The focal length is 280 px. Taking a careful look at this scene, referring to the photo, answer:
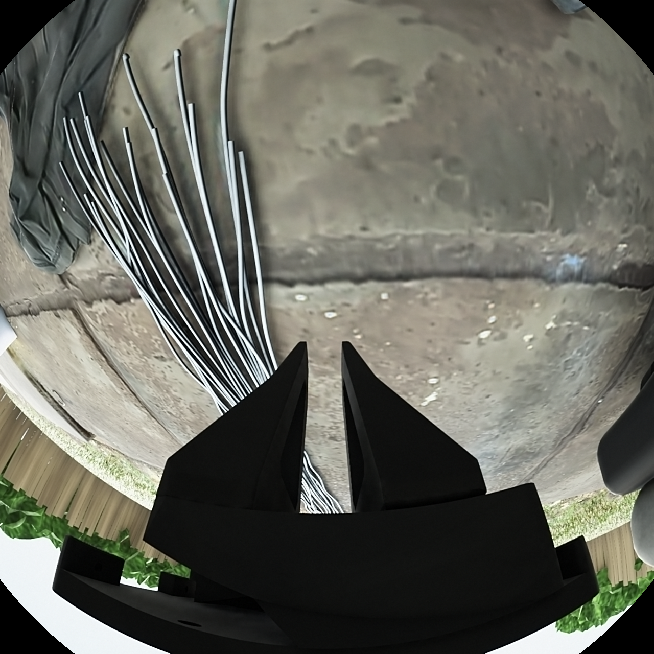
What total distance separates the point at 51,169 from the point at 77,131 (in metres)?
0.076

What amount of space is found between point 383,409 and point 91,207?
0.766 ft

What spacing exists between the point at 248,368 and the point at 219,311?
0.193ft

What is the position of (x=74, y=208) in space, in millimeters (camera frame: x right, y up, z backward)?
(-219, 103, -163)

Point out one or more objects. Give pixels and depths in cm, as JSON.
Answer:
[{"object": "silver wire", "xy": [206, 332], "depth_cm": 21.1}]

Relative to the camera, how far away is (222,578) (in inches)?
1.16

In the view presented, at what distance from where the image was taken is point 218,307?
187mm

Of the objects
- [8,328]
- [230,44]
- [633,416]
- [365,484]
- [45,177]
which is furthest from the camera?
[8,328]

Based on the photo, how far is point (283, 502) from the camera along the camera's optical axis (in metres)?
0.061

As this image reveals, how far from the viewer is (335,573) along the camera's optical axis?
0.102ft

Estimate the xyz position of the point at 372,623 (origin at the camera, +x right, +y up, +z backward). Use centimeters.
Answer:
(0.6, -4.1, -2.4)

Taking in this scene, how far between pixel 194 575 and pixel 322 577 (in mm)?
60

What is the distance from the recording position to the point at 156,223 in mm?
163

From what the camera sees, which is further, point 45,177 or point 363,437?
point 45,177

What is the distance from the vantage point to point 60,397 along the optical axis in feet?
1.705

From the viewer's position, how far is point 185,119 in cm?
11.4

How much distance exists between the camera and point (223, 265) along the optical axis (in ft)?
0.552

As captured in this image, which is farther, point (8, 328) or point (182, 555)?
point (8, 328)
